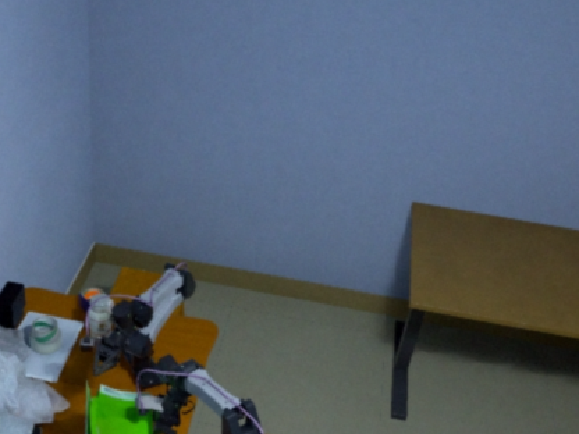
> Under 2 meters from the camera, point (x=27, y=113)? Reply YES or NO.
NO.
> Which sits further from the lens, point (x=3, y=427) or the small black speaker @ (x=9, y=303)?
Looks like the small black speaker @ (x=9, y=303).
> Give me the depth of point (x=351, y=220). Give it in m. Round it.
Somewhere near 4.1 meters.
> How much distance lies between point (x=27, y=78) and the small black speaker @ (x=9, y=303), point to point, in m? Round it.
About 0.9 meters apart.
